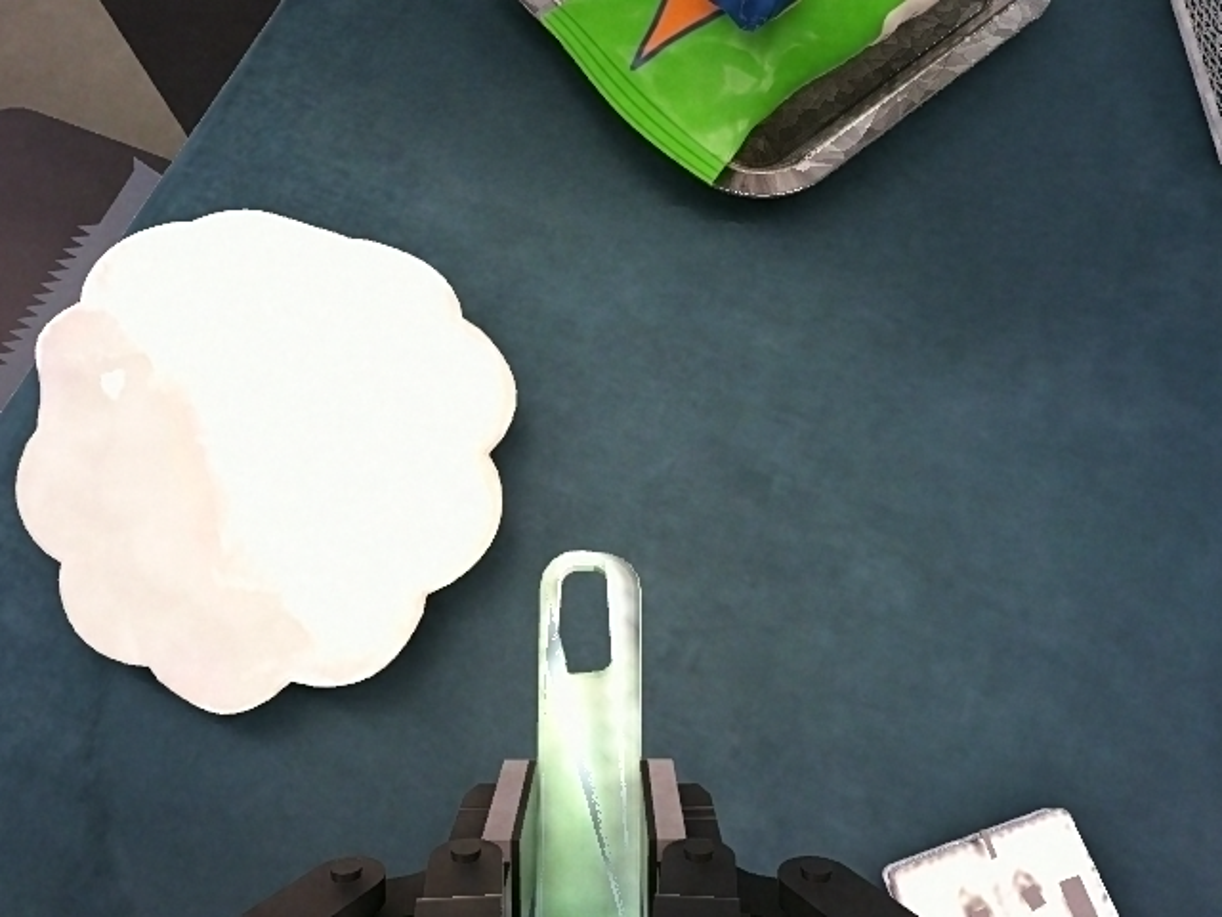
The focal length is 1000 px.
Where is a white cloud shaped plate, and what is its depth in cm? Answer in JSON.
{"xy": [163, 476], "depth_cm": 32.3}
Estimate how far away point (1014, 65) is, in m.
0.405
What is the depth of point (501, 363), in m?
0.331
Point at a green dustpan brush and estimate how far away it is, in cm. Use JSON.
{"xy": [583, 780], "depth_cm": 20.4}
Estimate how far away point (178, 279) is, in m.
0.343
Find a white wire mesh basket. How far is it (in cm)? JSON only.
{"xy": [1217, 125], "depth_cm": 39.0}
